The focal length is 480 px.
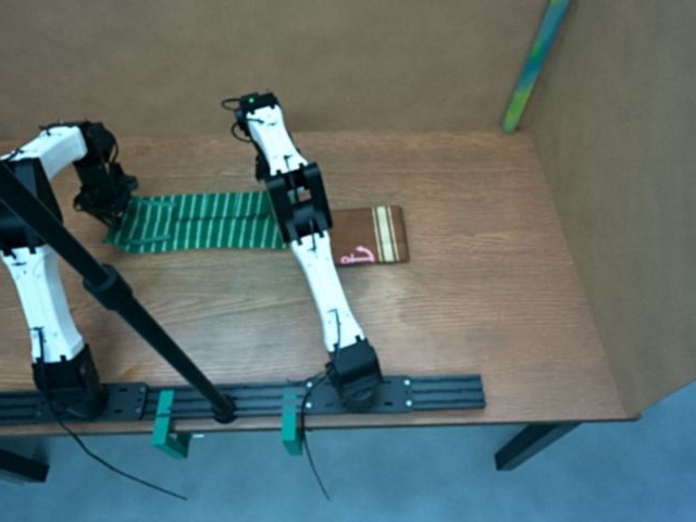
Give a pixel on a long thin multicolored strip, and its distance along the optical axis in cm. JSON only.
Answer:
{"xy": [560, 8], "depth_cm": 105.6}

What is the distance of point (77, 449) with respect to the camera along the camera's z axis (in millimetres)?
1595

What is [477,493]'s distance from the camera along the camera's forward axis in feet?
4.964

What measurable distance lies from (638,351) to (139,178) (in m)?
1.205

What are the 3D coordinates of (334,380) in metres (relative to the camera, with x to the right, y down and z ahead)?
(-0.023, 0.199, 0.802)

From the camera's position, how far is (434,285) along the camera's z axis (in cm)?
107.4

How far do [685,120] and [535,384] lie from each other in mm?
525

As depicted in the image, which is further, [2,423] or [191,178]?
[191,178]

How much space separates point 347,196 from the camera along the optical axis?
1221mm

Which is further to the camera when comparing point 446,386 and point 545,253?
point 545,253

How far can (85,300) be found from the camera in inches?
41.80

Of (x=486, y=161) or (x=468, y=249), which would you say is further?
(x=486, y=161)

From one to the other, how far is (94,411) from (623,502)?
1.534 meters

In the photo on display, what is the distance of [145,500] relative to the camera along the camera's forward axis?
1.508 m

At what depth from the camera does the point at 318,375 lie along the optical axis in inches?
37.87

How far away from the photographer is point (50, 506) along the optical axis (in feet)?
4.928

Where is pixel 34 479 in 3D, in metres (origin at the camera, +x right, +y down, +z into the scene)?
(-0.979, 0.680, 1.487)

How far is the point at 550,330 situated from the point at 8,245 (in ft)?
3.288
